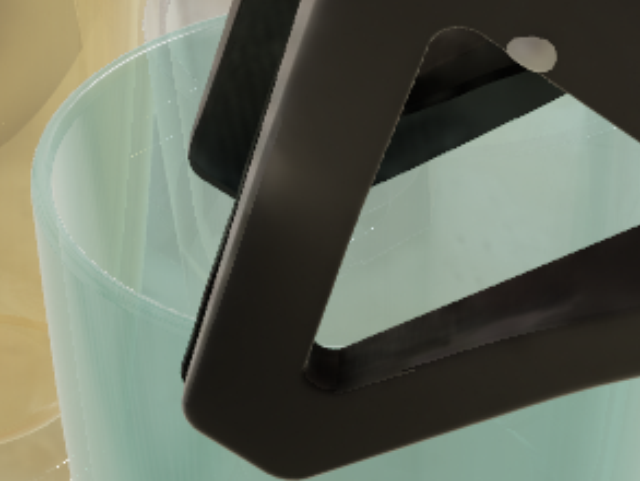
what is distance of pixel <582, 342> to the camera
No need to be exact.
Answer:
It's 9 inches away.
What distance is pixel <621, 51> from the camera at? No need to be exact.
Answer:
Maybe 8 inches.
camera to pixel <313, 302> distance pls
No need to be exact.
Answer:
9 inches, roughly.
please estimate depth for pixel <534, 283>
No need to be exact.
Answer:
I'd say 9 inches.
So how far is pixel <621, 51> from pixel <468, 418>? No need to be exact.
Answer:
Just about 2 inches.
